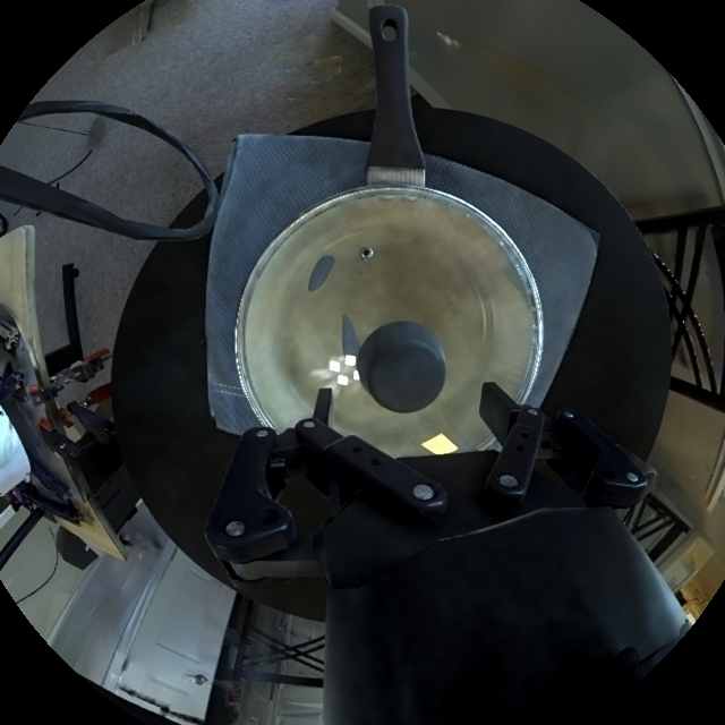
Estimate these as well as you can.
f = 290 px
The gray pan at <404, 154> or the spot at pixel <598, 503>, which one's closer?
the spot at pixel <598, 503>
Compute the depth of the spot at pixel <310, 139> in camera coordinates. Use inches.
8.8 in
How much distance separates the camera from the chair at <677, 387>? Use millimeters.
399 mm
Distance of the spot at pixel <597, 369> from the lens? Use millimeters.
327 mm
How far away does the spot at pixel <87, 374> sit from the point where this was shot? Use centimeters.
29.4 cm
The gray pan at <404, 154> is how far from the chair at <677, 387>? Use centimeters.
78.8 cm
